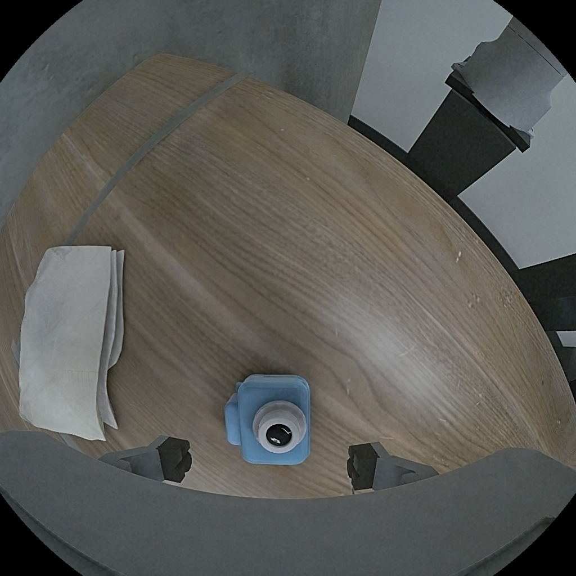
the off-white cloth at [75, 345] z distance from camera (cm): 15.4
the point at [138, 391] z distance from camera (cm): 17.1
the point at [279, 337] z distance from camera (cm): 17.9
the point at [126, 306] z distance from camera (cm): 18.1
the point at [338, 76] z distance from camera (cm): 70.5
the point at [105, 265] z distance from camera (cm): 17.2
